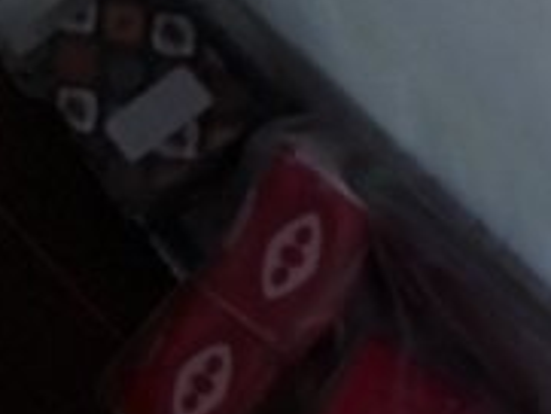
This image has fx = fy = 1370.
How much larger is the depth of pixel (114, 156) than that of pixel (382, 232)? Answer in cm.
Approximately 14.7 centimetres
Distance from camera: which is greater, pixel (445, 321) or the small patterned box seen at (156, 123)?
The small patterned box seen at (156, 123)
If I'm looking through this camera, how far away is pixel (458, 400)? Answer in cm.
Approximately 83.7 centimetres
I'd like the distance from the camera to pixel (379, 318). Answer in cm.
Approximately 86.2 centimetres
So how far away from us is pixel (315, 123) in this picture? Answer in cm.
Approximately 88.4 centimetres
